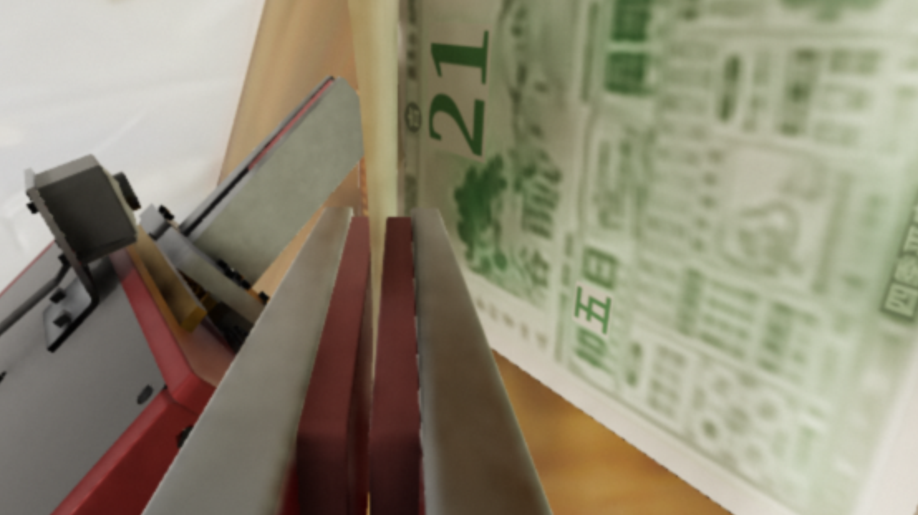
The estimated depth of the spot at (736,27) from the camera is 10 centimetres.
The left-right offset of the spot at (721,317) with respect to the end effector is 7 centimetres to the right.
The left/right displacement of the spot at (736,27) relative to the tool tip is 6 centimetres to the right.
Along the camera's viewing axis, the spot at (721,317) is 12 centimetres out.
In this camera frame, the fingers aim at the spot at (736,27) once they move up.
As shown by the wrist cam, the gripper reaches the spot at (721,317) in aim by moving down.
